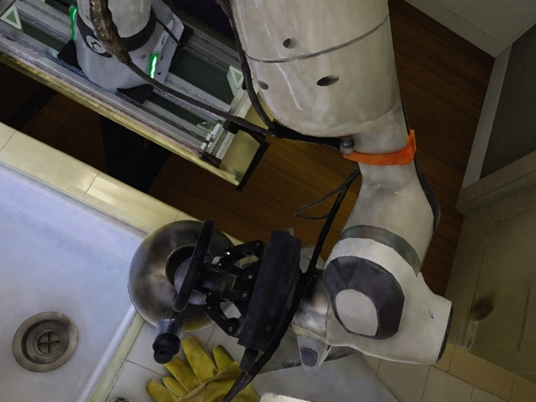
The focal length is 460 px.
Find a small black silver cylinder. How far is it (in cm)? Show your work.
Position in the image: (168, 331)
Edges: (161, 364), (173, 318)
Span in pixels = √((173 - 161)² + (364 - 318)²) = 48 px
Actual span ≈ 6.7 cm
Distance from the camera = focal length × actual span / span in pixels = 460 × 6.7 / 48 = 64.2 cm
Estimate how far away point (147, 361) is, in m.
0.782
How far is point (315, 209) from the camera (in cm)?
201.1
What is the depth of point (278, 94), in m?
0.330
